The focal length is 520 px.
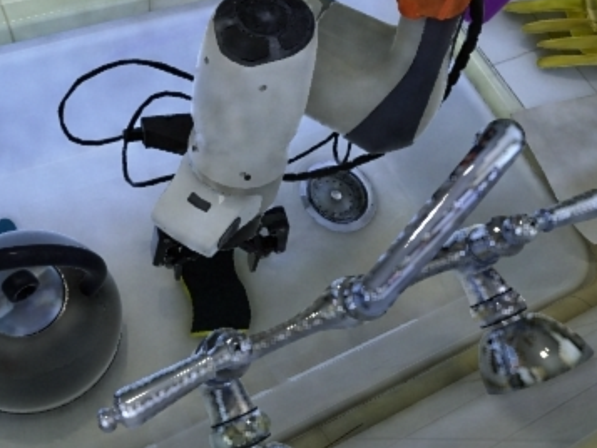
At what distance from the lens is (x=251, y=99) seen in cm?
34.9

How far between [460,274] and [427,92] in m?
0.135

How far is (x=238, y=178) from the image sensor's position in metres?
0.414

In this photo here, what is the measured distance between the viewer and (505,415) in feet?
1.020

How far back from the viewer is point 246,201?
431mm

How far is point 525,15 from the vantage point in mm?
726

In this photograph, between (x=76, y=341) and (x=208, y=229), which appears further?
(x=76, y=341)

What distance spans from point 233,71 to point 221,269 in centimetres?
34.2

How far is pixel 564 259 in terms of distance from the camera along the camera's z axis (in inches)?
24.92

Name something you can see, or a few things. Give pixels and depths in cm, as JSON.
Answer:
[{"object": "faucet spout", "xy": [402, 259], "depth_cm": 32.7}, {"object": "faucet lever", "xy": [228, 350], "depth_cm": 25.5}, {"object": "steel kettle", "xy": [24, 361], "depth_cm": 43.6}]

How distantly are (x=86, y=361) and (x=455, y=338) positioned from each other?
0.367 m

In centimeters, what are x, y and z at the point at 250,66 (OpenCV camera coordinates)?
(-3.4, -10.3, 33.4)

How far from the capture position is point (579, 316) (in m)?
0.548

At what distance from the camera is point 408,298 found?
28.22 inches

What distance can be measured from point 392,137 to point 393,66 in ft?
0.186

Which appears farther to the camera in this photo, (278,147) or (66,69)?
(66,69)

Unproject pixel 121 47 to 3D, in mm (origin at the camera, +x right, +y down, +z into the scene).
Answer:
(-212, -209, 587)
